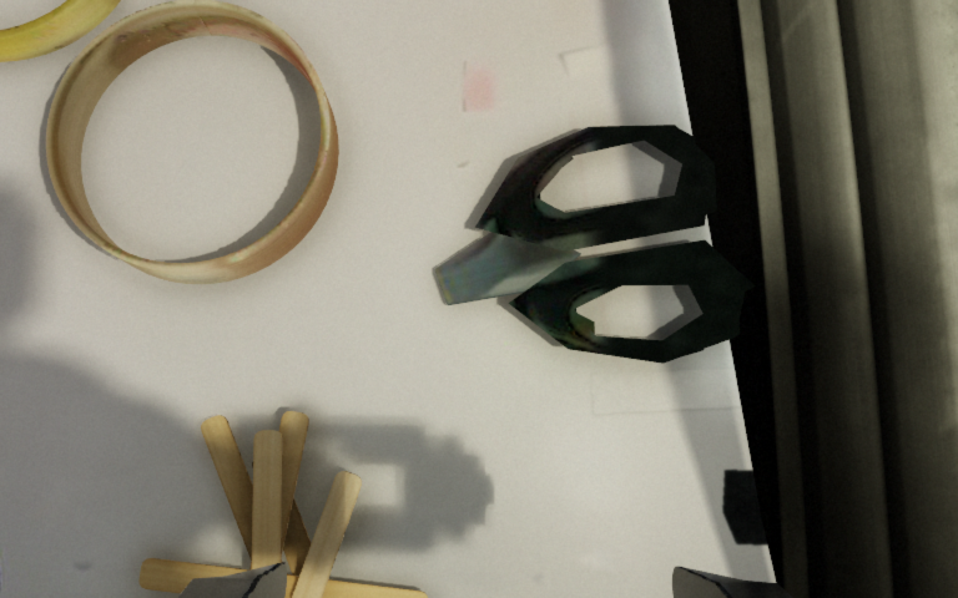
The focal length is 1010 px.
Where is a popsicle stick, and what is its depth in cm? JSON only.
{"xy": [220, 427], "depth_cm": 32.3}
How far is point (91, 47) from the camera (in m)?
0.324
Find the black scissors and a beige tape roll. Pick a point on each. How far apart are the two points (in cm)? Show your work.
Black scissors: pixel (537, 272), depth ≈ 33.1 cm
Beige tape roll: pixel (99, 52), depth ≈ 32.8 cm
Offset across the image ≈ 16.0 cm
Depth offset = 33.1 - 32.8 = 0.3 cm
Distance = sqrt(offset across the image^2 + depth offset^2) = sqrt(16.0^2 + 0.3^2) = 16.0 cm
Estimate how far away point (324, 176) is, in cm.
32.3
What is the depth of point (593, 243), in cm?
32.6
